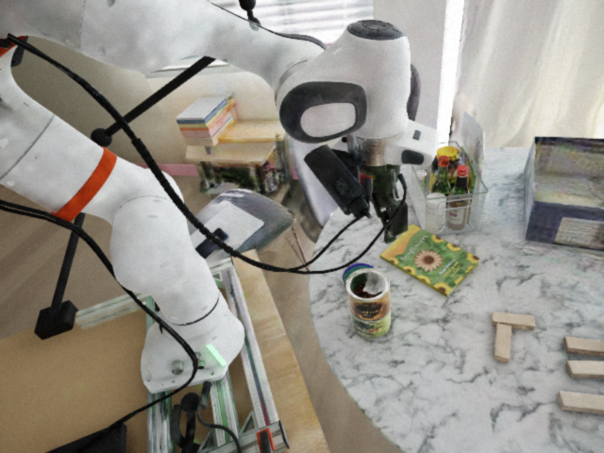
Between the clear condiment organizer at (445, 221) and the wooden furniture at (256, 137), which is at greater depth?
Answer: wooden furniture
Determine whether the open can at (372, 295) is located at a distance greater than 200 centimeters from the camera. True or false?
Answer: False.
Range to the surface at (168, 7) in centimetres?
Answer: 37.5
